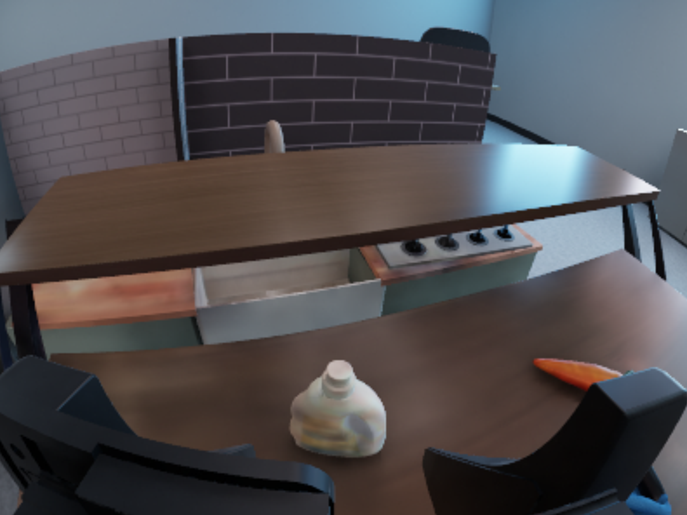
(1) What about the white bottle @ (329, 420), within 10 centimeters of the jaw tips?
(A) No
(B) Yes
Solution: (B) Yes
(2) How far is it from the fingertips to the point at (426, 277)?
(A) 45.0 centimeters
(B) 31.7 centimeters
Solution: (A) 45.0 centimeters
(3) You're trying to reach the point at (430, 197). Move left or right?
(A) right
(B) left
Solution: (A) right
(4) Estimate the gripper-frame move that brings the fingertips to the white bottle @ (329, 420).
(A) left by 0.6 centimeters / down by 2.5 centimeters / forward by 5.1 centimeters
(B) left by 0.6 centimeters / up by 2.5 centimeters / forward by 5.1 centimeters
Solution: (A) left by 0.6 centimeters / down by 2.5 centimeters / forward by 5.1 centimeters
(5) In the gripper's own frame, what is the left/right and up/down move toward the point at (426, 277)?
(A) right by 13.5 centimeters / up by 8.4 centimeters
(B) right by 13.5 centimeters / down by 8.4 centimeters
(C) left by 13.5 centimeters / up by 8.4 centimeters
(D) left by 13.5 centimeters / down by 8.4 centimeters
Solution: (B) right by 13.5 centimeters / down by 8.4 centimeters
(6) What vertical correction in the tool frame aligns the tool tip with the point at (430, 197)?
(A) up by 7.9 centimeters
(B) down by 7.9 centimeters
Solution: (A) up by 7.9 centimeters
